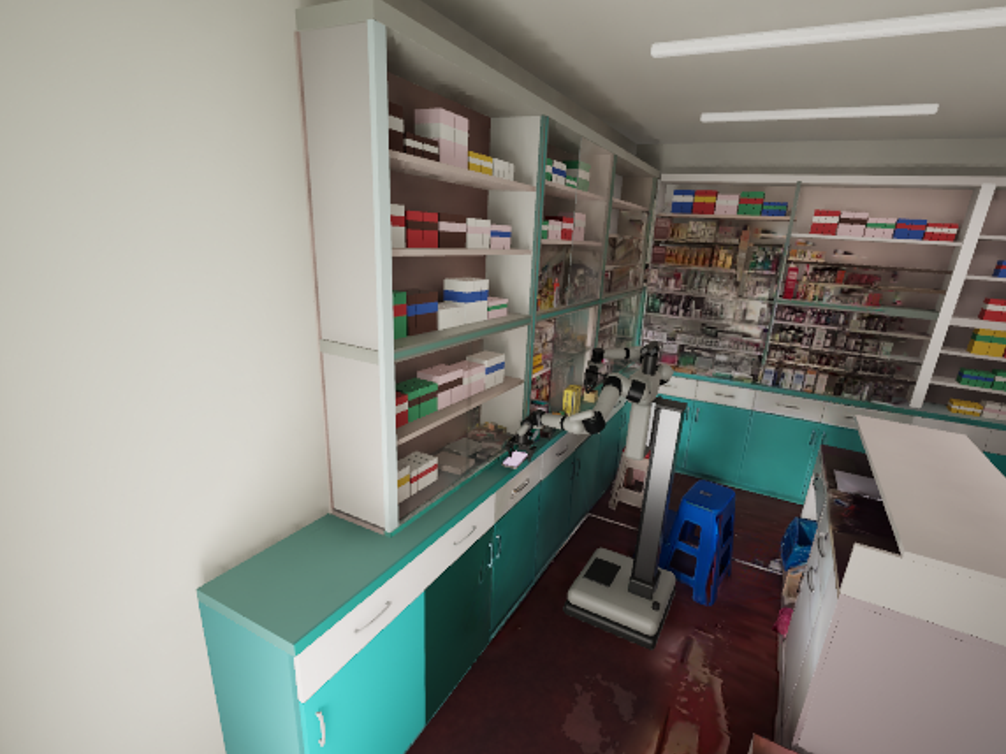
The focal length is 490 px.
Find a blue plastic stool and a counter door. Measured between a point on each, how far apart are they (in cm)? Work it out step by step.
Blue plastic stool: at (716, 524), depth ≈ 268.1 cm
Counter door: at (368, 705), depth ≈ 158.5 cm
Offset across the image ≈ 156.5 cm
Depth offset = 268.1 - 158.5 = 109.6 cm
Distance = sqrt(offset across the image^2 + depth offset^2) = sqrt(156.5^2 + 109.6^2) = 191.1 cm
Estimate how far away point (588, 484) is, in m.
3.417
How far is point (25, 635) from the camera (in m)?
1.135
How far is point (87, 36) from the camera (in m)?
1.024
